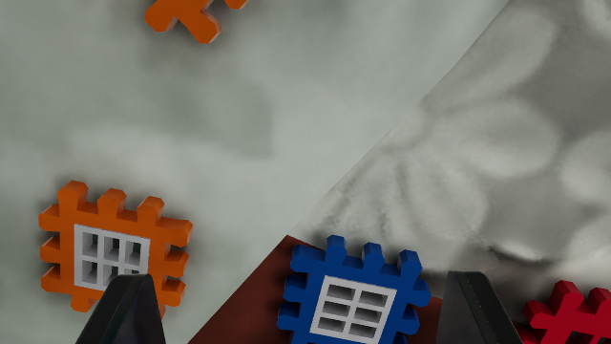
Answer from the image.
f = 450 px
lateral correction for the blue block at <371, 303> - Right
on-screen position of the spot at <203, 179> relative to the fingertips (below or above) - Above
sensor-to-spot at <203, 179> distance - 142 millimeters
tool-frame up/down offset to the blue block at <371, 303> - Down 45 millimeters
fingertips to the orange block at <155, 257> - 76 millimeters
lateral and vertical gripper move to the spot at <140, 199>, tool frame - Left 53 millimeters, then down 11 millimeters
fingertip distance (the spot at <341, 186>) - 58 millimeters
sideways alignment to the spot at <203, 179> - Left 31 millimeters
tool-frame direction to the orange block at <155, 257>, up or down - Down
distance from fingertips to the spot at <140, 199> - 79 millimeters
